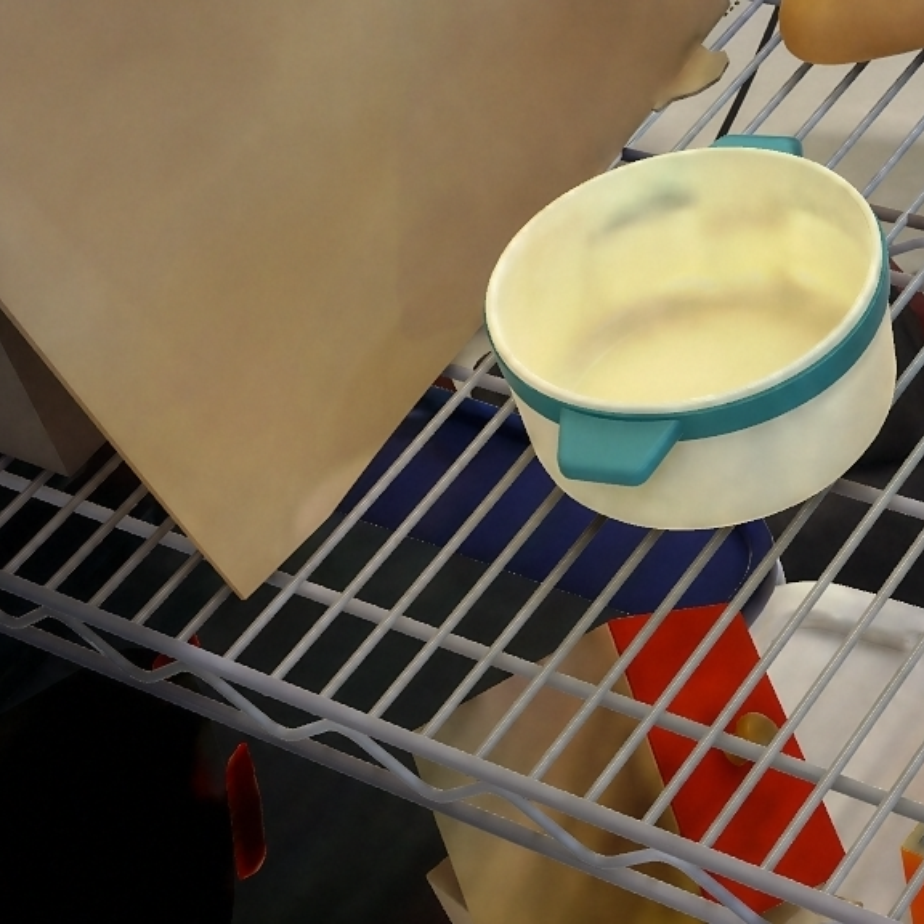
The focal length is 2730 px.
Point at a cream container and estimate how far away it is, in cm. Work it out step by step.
Location: (757, 344)
Endpoints: (515, 400), (890, 275)
Apparent size = √((890 - 515)² + (400 - 275)²) = 395 px
True size ≈ 11.9 cm
Depth = focal length × true size / apparent size = 2730 × 11.9 / 395 = 82.2 cm
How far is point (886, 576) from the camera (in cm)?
170.6
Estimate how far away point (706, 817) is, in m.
0.994
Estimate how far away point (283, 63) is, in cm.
90.1
